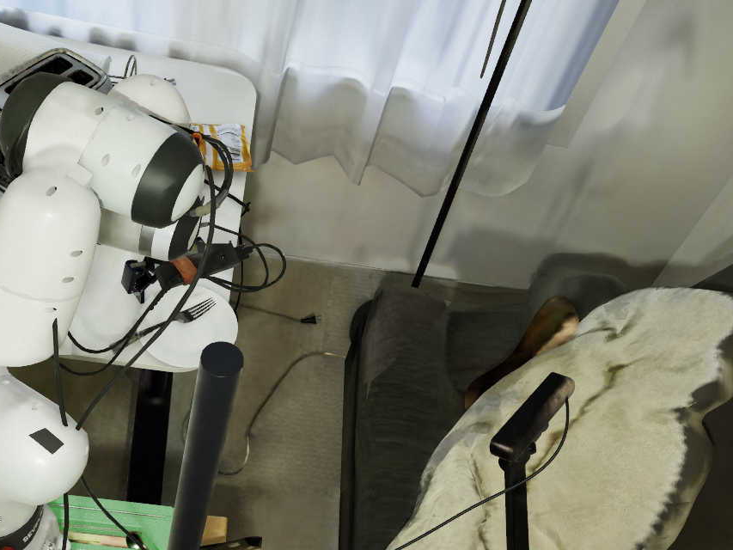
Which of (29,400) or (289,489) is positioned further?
(289,489)

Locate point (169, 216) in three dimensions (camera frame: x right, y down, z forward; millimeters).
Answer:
(-205, -60, 968)

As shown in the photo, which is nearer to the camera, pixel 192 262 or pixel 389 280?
pixel 192 262

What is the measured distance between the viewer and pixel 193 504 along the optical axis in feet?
2.546

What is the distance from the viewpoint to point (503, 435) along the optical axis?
4.172ft

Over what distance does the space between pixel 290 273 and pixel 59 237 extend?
71.25 inches

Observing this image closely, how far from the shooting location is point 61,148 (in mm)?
936

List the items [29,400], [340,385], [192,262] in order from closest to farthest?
[29,400]
[192,262]
[340,385]

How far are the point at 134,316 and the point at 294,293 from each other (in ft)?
3.540

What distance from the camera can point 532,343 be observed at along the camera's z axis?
190.5 centimetres

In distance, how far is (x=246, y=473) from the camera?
2.280 meters

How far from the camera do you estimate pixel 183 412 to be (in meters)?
2.346

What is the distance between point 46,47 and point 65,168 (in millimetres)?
970

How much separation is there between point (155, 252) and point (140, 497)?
0.994 m

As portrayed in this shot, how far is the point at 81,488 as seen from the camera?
85.12 inches

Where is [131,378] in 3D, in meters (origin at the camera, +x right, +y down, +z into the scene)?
(-0.601, 0.264, 2.372)

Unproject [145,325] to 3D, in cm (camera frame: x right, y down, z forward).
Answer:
(-37.5, 8.5, 158.0)

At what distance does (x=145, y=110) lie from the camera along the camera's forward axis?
102.8 cm

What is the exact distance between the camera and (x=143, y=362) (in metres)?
1.548

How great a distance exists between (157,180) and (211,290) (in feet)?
2.446

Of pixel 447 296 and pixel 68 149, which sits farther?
pixel 447 296

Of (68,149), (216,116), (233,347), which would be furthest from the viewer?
(216,116)

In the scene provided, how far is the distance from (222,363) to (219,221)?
117.1 centimetres
